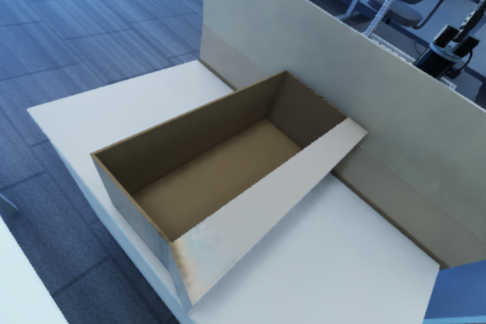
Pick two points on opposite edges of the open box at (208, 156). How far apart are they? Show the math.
Actual size ≈ 23.2 cm
Opposite edges: (171, 119), (277, 224)
Size in pixels = √((277 − 171)² + (224 − 119)²) = 149 px
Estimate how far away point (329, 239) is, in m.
0.485
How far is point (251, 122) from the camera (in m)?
0.592
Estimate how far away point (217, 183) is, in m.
0.487
